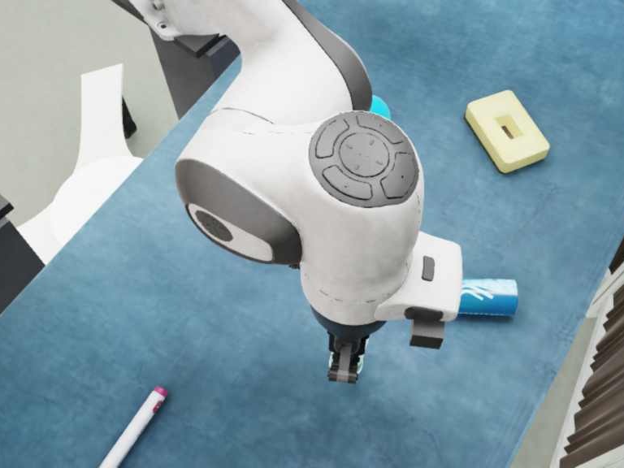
I need to know which of the yellow block @ [509, 133] and the white rod @ [145, 409] is farther from the camera. Reply in plain English.
Answer: For the yellow block @ [509, 133] versus the white rod @ [145, 409], the deeper object is the yellow block.
I need to know which of the spot at pixel [430, 27] and the spot at pixel [218, 299] is farther from the camera. Reply in plain English.
Answer: For the spot at pixel [430, 27] versus the spot at pixel [218, 299], the deeper object is the spot at pixel [430, 27].
I need to know which of the spot at pixel [227, 51] and the blue spray bottle @ [490, 293] is farther from the camera. Reply in plain English.
Answer: For the spot at pixel [227, 51] versus the blue spray bottle @ [490, 293], the deeper object is the spot at pixel [227, 51].
I need to know which of the spot at pixel [410, 23] and the spot at pixel [50, 456] is farther from the camera. Reply in plain English.
Answer: For the spot at pixel [410, 23] versus the spot at pixel [50, 456], the deeper object is the spot at pixel [410, 23].
I need to know which of the spot at pixel [497, 61] and the spot at pixel [184, 194] is farther from the camera. Reply in plain English.
Answer: For the spot at pixel [497, 61] versus the spot at pixel [184, 194], the deeper object is the spot at pixel [497, 61].
